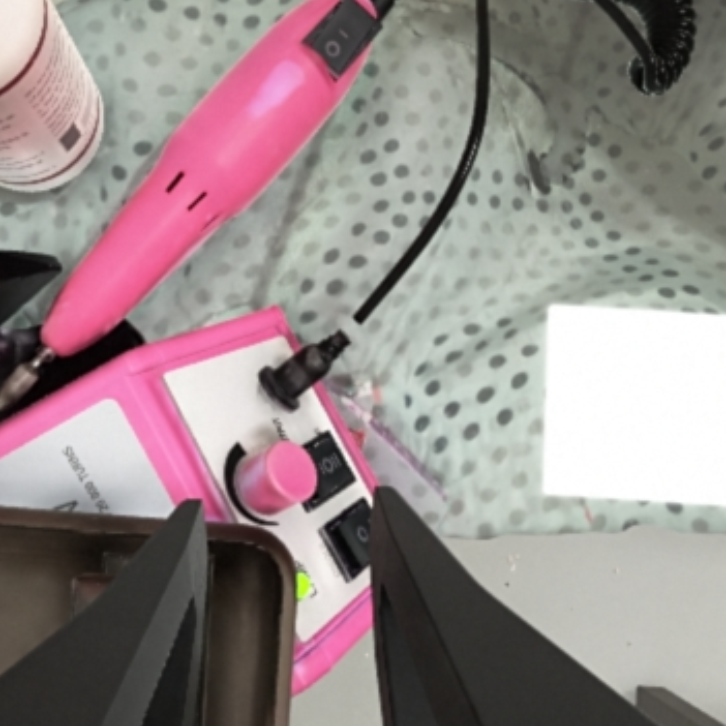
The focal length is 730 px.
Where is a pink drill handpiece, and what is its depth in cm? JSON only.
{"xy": [232, 139], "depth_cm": 19.5}
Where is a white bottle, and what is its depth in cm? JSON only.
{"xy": [52, 114], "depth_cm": 19.0}
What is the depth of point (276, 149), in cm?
20.1
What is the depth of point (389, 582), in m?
0.094
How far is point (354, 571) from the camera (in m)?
0.178
